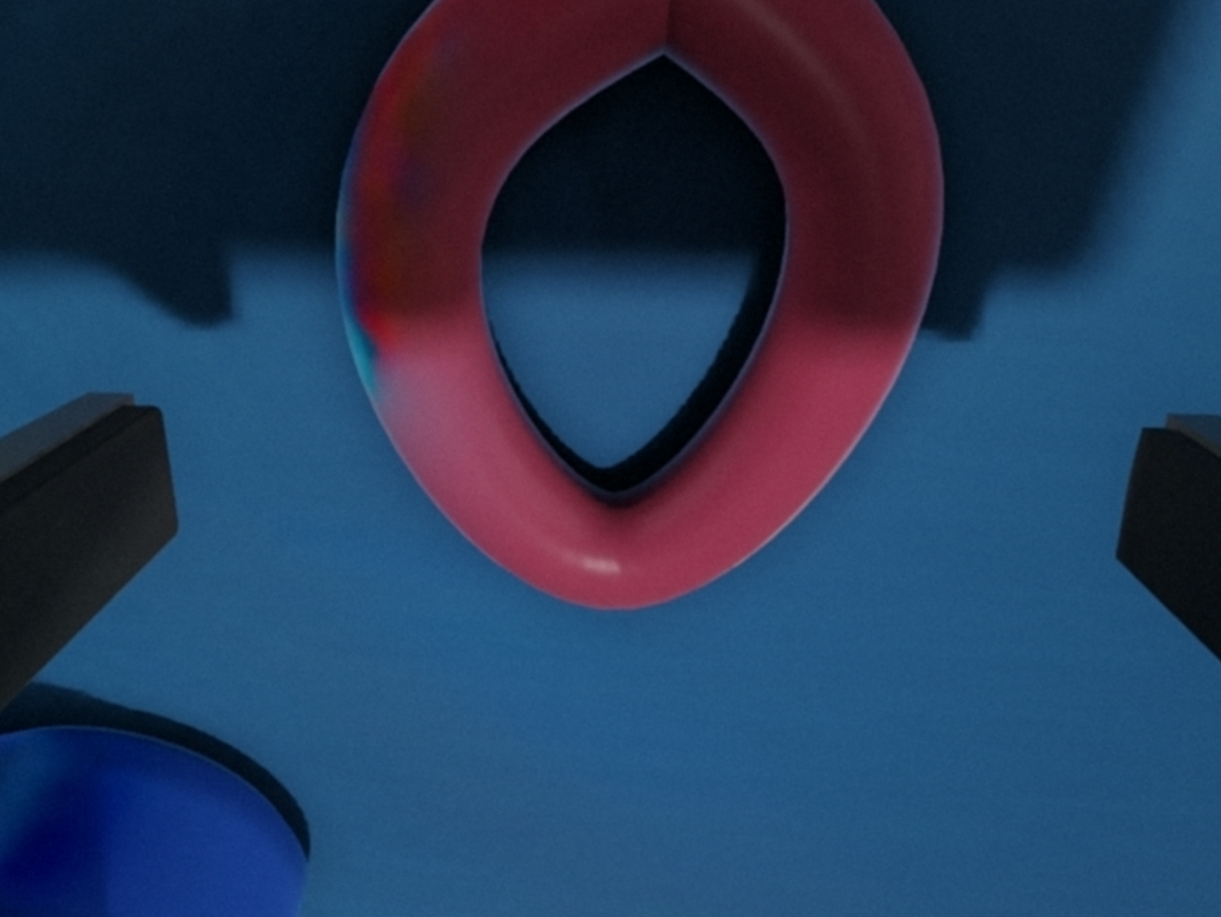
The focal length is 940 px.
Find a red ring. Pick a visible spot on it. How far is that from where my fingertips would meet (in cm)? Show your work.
Where the fingertips would meet: at (638, 479), depth ≈ 8.2 cm
Red ring: at (855, 168), depth ≈ 8.8 cm
Ahead = object depth - fingertip depth = 8.8 - 8.2 = 0.6 cm
Right of the fingertips ≈ 2.1 cm
Down from the fingertips ≈ -2.8 cm
Distance = √(ahead² + right² + down²) = √(0.6² + 2.1² + (-2.8)²) = 3.6 cm
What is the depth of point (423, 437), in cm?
10.8
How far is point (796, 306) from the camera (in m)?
0.101
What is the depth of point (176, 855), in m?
0.148
